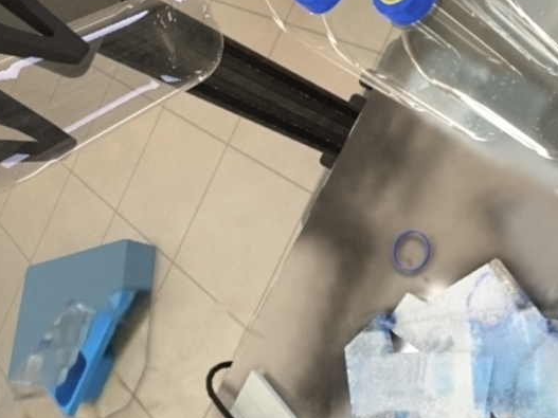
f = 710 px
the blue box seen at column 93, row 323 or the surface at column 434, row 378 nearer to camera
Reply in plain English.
For the blue box seen at column 93, row 323 versus the surface at column 434, row 378, closer to the camera is the surface at column 434, row 378.
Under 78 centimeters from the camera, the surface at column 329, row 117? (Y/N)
N.
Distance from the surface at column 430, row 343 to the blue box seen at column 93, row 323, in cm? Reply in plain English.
The estimated distance from the surface at column 430, row 343 to the blue box seen at column 93, row 323 is 178.4 centimeters.
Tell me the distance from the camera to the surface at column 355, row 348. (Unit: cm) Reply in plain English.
The range from the camera to the surface at column 355, row 348 is 53.0 centimeters.
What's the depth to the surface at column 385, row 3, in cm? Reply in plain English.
By my estimate, the surface at column 385, row 3 is 32.3 centimeters from the camera.
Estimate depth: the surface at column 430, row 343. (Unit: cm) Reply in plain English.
Seen from the camera, the surface at column 430, row 343 lies at a depth of 49.2 centimeters.
